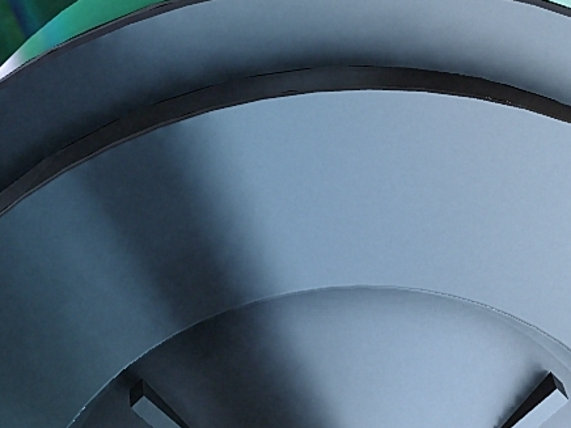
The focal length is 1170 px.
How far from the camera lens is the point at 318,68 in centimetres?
11.2

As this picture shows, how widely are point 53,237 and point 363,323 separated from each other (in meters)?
0.033

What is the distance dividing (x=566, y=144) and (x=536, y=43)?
0.011 metres

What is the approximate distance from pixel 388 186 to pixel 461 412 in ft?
0.092

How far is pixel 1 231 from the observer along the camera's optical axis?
4.22 inches

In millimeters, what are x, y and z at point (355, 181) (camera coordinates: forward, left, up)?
(109, -6, 3)

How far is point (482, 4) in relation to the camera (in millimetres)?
112

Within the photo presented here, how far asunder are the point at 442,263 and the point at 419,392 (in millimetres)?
16

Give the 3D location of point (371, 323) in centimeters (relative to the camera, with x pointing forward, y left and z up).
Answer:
(12.0, -0.9, -1.1)

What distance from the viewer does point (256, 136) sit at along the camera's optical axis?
4.19 inches

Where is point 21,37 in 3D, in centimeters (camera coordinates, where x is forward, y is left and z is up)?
(30.1, 6.8, 4.5)

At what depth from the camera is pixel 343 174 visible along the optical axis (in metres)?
0.108

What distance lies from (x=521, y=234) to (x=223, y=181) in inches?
1.14

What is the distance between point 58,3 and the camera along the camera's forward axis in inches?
11.75

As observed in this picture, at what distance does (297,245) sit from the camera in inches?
4.37

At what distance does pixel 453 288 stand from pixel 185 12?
0.121 feet

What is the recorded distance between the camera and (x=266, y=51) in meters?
0.112

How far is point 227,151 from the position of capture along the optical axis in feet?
0.350
